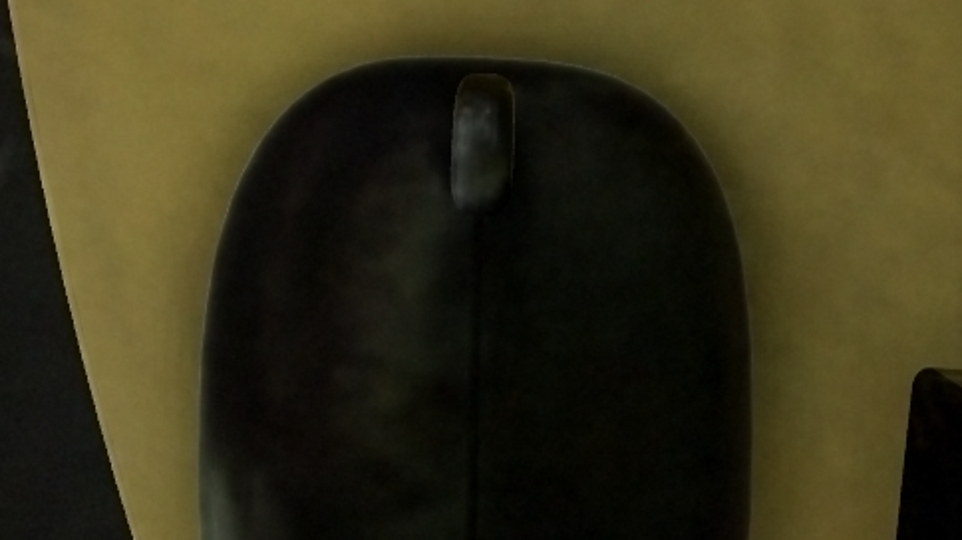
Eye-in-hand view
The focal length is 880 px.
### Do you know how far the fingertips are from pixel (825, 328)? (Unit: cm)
~5.4 cm

